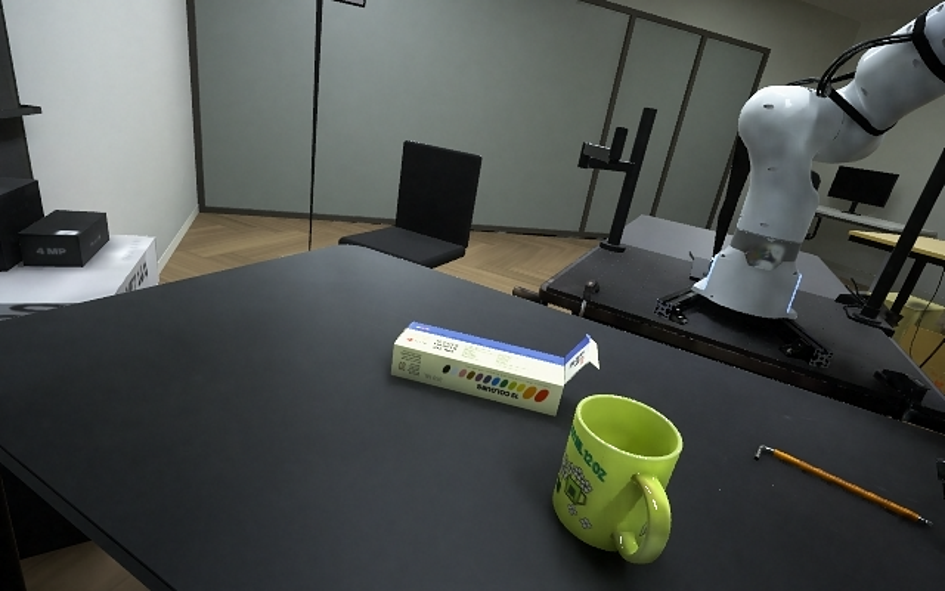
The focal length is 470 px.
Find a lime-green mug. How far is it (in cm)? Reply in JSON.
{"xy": [620, 470], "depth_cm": 35.4}
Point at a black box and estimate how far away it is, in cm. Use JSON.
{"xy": [49, 246], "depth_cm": 95.8}
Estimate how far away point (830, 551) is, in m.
0.421
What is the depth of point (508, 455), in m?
0.472
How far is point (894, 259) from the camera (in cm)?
101.0
